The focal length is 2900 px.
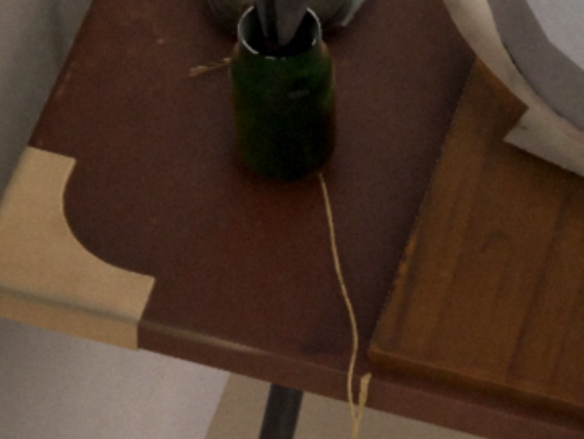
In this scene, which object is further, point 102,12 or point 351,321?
point 102,12

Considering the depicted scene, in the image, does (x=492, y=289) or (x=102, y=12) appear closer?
(x=492, y=289)

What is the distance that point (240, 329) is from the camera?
1.269m

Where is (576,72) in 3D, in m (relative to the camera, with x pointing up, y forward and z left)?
(0.033, 0.650, -0.064)

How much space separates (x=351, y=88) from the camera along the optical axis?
1360 mm

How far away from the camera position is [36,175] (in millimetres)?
1319

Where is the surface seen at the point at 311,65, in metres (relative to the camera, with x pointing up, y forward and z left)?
(0.067, 1.270, -0.008)

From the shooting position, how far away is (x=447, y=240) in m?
1.291

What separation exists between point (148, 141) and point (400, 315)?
6.10 inches

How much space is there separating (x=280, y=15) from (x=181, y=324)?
142 mm

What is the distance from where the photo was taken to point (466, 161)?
51.99 inches

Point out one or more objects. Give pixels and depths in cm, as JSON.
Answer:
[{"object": "tan string", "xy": [366, 378], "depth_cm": 125.2}, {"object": "green jar", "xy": [288, 135], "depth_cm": 129.0}]

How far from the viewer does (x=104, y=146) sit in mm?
1333

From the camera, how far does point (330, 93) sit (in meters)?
1.288

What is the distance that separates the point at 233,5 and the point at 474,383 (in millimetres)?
234

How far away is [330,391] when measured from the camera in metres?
1.268

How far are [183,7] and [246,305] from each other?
181 mm
